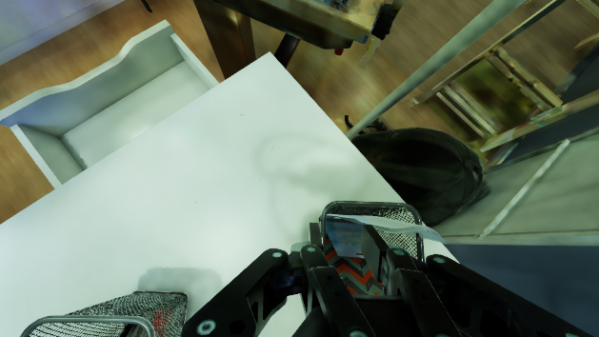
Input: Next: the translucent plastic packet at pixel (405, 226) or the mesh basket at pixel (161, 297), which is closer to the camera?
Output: the translucent plastic packet
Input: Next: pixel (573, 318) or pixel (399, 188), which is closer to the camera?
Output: pixel (573, 318)
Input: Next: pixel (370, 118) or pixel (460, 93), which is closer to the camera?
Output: pixel (370, 118)
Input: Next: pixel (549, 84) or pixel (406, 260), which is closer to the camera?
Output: pixel (406, 260)
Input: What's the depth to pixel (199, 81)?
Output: 49.1 centimetres
